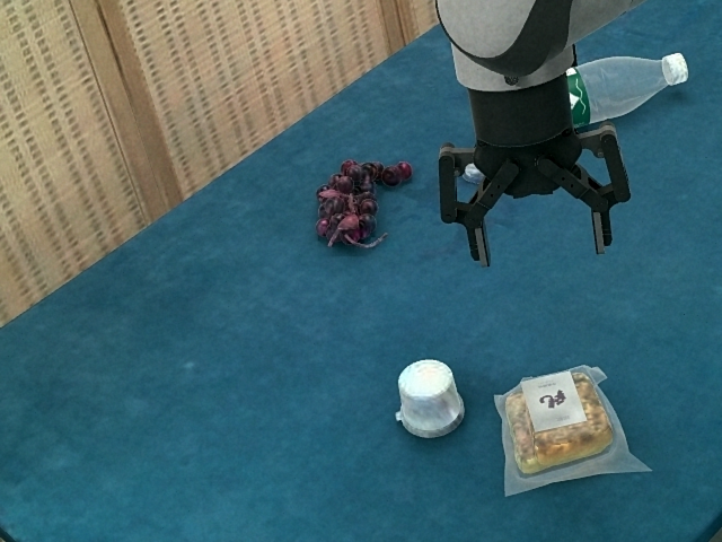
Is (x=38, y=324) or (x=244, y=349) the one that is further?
(x=38, y=324)

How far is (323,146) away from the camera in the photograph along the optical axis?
1.521 meters

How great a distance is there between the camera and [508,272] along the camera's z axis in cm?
130.5

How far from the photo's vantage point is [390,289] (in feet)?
4.323

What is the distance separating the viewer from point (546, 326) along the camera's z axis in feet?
4.067

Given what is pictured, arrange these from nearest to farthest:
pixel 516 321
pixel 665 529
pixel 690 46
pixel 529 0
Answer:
pixel 529 0 → pixel 665 529 → pixel 516 321 → pixel 690 46

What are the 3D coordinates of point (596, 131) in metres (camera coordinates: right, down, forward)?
(0.180, -0.106, 1.018)

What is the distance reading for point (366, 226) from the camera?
1373 millimetres

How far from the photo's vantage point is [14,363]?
1339mm

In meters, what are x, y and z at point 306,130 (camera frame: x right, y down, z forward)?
(-0.064, -0.163, 1.551)

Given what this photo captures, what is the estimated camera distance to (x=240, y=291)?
4.451 ft

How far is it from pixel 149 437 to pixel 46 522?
0.391 ft

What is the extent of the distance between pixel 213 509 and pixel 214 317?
0.245 metres

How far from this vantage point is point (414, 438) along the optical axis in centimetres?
116.7

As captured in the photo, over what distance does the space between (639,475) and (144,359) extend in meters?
0.496

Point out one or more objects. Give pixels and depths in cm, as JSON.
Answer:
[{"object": "white tapered cylinder", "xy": [420, 402], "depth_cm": 114.0}, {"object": "food package", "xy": [545, 425], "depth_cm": 108.1}]

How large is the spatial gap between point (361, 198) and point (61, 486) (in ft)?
1.422

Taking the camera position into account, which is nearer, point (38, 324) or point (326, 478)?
point (326, 478)
